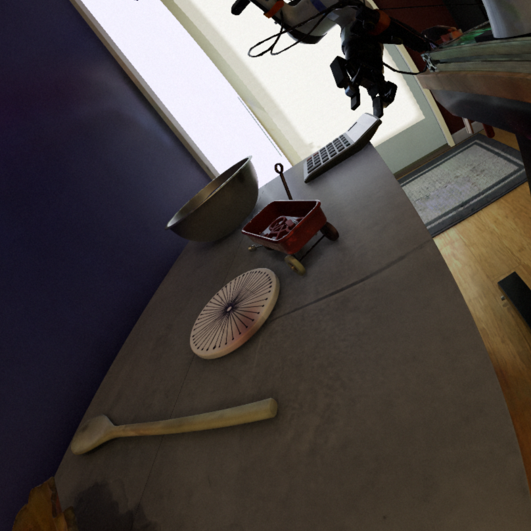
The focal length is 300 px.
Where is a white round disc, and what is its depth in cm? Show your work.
Pixel: (242, 303)
Endpoints: (195, 353), (275, 274)
Span in the image = sqrt((275 - 195)^2 + (353 - 274)^2) = 112 px
True span: about 9.9 cm
Depth = focal length * true span / span in the image = 300 * 9.9 / 112 = 26.5 cm
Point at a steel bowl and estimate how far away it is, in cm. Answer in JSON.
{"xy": [200, 213], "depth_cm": 42.4}
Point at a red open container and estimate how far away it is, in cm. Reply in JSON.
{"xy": [319, 219], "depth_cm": 22.8}
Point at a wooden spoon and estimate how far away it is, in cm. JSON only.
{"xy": [105, 430], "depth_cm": 21.4}
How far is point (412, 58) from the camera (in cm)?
150.3
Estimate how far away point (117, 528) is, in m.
0.118
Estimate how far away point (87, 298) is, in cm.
41.0
